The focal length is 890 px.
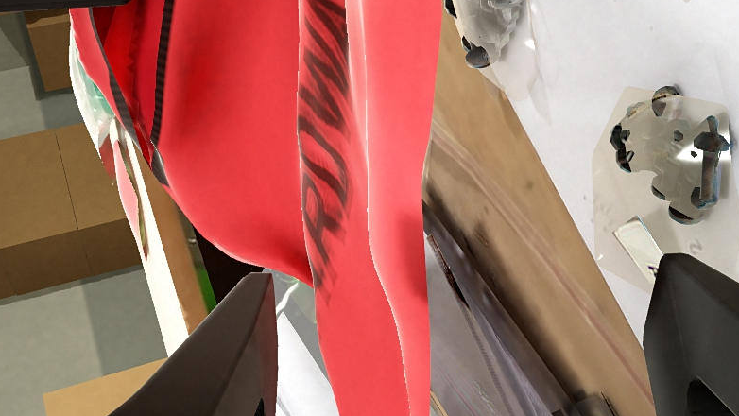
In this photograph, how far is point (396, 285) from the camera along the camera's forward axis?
0.376 feet

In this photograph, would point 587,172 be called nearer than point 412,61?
No

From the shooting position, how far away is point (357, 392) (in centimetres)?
15.1

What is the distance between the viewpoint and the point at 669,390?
100mm

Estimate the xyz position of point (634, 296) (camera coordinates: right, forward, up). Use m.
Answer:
(0.102, 0.341, -0.034)

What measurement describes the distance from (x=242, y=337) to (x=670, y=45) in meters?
0.236

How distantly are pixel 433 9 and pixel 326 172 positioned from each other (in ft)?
0.245

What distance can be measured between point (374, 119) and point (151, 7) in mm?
112

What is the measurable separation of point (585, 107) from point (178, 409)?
293 millimetres

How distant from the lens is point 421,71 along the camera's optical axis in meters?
0.091

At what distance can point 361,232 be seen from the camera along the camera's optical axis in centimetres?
14.5

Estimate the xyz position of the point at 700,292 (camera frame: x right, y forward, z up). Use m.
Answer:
(0.034, 0.091, -0.009)

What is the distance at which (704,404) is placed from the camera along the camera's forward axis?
9.5cm

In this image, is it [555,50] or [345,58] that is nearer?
[345,58]

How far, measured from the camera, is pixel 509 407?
427 millimetres

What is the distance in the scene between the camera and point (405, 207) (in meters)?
0.103

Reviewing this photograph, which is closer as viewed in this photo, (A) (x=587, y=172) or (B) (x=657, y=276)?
(B) (x=657, y=276)
